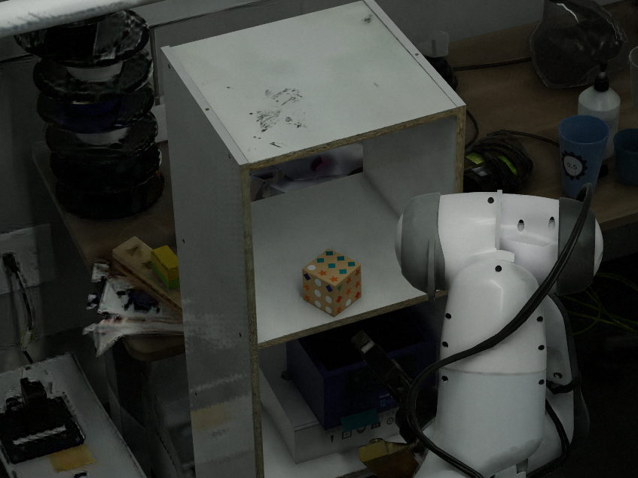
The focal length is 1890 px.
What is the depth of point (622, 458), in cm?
383.7
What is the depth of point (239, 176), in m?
2.335
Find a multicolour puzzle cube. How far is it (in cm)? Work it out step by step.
Pixel: (343, 289)
Edge pixels: (317, 307), (346, 256)
Size in the image = √((346 - 317)² + (307 - 256)²) = 59 px
Real size ≈ 7.9 cm
Distance = focal length · real size / size in the image = 1890 · 7.9 / 59 = 253.1 cm
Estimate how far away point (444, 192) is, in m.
2.520
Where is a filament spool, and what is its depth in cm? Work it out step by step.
Pixel: (129, 63)
Edge pixels: (50, 95), (149, 38)
Size in the image = √((149 - 50)² + (95 - 38)²) = 114 px
Real size ≈ 19.2 cm
Distance = focal length · real size / size in the image = 1890 · 19.2 / 114 = 318.3 cm
